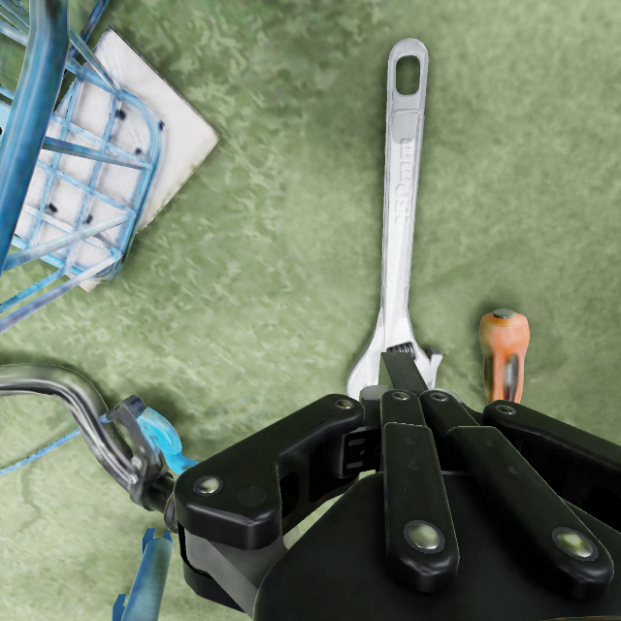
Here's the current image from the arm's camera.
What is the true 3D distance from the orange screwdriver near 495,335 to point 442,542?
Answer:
227 millimetres.
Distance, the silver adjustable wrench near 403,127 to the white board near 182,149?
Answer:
144 millimetres.
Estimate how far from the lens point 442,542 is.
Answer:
69 millimetres.
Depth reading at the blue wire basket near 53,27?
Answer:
111 millimetres.
